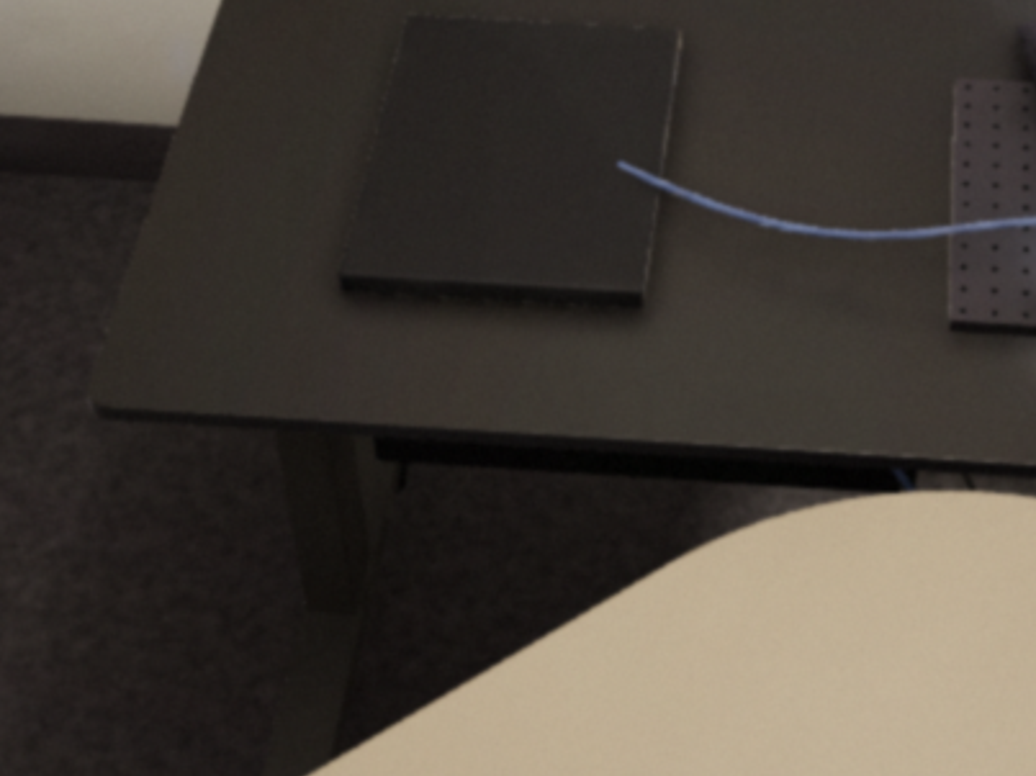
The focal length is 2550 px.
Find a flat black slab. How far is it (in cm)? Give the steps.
Pixel: (476, 142)
Endpoints: (370, 151), (663, 169)
Apparent size = sqrt((663 - 370)**2 + (169 - 151)**2) = 294 px
Real size ~ 25.1 cm
Depth = focal length * real size / apparent size = 2550 * 25.1 / 294 = 217.7 cm
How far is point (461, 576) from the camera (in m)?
2.808
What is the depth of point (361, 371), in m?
2.035
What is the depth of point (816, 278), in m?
2.114
